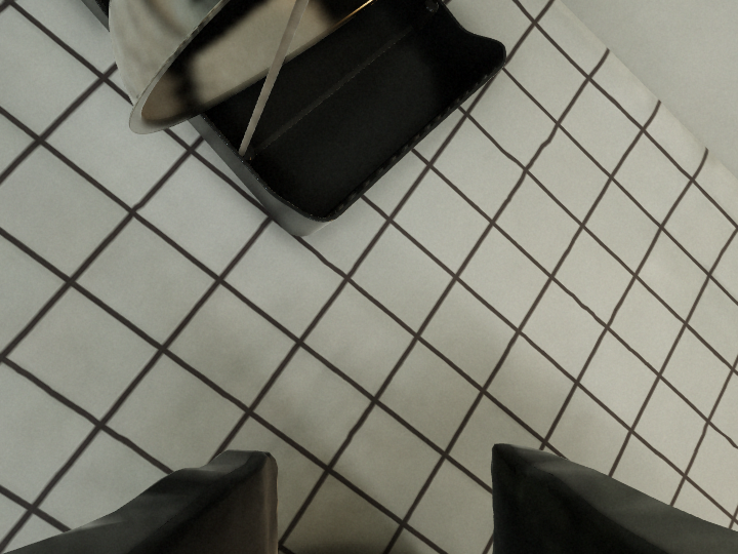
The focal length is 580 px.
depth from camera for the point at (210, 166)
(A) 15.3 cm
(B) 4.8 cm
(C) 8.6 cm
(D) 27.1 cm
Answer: (D) 27.1 cm
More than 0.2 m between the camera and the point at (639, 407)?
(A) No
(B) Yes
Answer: (B) Yes
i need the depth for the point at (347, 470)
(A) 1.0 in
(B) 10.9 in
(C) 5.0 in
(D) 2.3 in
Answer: (B) 10.9 in
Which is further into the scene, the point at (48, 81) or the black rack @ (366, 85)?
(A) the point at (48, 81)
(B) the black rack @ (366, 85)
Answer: (B) the black rack @ (366, 85)
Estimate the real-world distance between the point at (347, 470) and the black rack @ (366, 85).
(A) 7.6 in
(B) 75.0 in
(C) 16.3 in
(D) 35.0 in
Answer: (A) 7.6 in
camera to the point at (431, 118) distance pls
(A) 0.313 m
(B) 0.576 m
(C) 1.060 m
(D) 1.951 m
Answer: (A) 0.313 m
